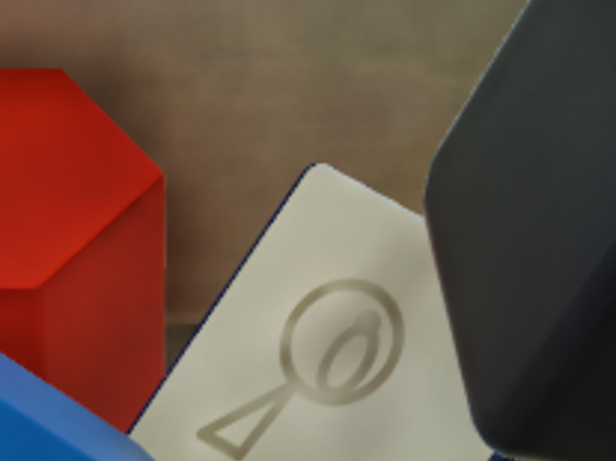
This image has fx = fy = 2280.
Pixel [444, 10] is at a depth of 22.2 centimeters.
In this image, the depth of pixel [525, 90] is roughly 11.4 centimeters.
The picture puts pixel [575, 221] at a depth of 10.6 centimeters.
Between pixel [218, 287] and pixel [531, 313], the one lying at greater depth is pixel [218, 287].
